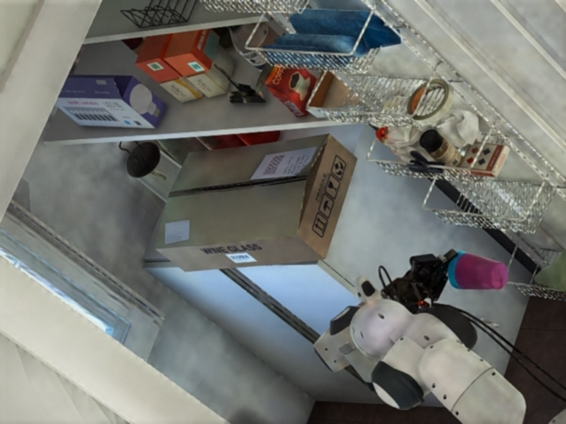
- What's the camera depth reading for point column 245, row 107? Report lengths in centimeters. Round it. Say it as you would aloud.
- four hundred eighty-one centimetres
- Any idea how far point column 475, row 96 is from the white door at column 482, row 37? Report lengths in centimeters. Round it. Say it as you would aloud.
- twenty-six centimetres
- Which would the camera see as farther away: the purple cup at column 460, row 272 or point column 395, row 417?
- point column 395, row 417
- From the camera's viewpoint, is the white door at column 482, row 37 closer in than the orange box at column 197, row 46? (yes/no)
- yes
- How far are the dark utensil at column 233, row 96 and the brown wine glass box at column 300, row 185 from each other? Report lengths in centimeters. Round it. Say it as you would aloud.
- thirty-one centimetres
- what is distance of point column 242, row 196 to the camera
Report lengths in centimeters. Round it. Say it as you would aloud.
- five hundred thirteen centimetres
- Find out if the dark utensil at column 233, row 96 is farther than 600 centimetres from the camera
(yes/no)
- no
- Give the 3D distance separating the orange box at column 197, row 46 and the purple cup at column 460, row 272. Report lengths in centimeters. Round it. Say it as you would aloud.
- eighty-four centimetres
